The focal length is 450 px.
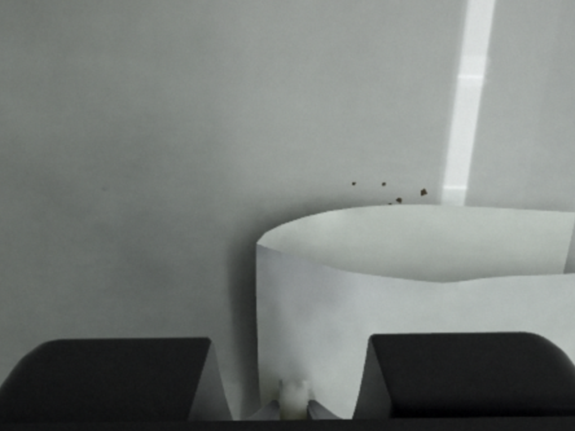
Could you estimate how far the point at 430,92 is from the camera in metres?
0.13

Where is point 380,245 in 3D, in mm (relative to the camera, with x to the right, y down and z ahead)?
(30, 10, 145)

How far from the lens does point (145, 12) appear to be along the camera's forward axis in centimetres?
12.6

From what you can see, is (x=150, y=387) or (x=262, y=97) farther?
(x=262, y=97)

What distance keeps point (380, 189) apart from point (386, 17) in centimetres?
5.0

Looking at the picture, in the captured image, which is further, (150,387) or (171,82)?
(171,82)

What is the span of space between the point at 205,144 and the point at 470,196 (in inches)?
3.38

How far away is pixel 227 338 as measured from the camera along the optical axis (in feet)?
0.52

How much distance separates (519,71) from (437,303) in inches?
2.86

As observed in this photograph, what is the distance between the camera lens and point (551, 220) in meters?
0.14

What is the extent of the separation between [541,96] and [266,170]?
86 millimetres

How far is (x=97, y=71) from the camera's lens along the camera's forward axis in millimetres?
130

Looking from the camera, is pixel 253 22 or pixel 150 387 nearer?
pixel 150 387

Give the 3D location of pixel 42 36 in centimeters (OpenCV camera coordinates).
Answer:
(-6.9, -5.0, 12.7)

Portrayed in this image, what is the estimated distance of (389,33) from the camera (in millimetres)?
129

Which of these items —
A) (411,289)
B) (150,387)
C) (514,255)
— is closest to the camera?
(150,387)

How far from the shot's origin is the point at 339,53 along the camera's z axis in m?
0.13

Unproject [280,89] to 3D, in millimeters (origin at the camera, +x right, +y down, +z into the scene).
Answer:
(-2, -37, 133)

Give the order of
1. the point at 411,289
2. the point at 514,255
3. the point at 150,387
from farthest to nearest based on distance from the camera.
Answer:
the point at 514,255 → the point at 411,289 → the point at 150,387

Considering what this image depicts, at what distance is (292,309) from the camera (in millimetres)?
129

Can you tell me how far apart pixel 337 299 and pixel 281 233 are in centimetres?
2.6

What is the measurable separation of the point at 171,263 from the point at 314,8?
9.0 cm

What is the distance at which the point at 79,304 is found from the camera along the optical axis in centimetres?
15.2
